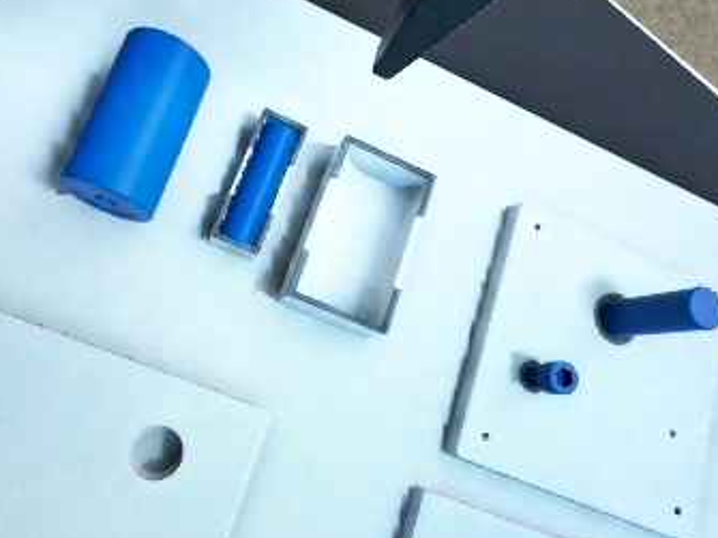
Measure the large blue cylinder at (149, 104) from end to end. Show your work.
Real size ≈ 6.5 cm
Endpoints: (99, 209), (181, 38)
Size in pixels = √((181 − 99)² + (209 − 38)²) = 190 px
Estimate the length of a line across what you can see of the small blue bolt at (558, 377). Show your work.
Real size ≈ 2.0 cm
Endpoints: (522, 377), (578, 377)
Size in pixels = 578 − 522 = 56 px
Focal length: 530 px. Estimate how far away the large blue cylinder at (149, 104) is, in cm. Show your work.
Distance from the camera = focal length × real size / size in pixels = 530 × 6.5 / 190 = 18.1 cm
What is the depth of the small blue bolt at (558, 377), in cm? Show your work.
Distance from the camera = focal length × real size / size in pixels = 530 × 2.0 / 56 = 18.9 cm
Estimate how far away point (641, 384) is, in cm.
22.2
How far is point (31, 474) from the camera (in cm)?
16.0
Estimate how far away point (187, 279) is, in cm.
19.5
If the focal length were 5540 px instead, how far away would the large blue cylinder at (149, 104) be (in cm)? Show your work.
Distance from the camera = focal length × real size / size in pixels = 5540 × 6.5 / 190 = 189.5 cm
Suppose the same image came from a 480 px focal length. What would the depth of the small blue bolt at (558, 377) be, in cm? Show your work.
Distance from the camera = focal length × real size / size in pixels = 480 × 2.0 / 56 = 17.1 cm
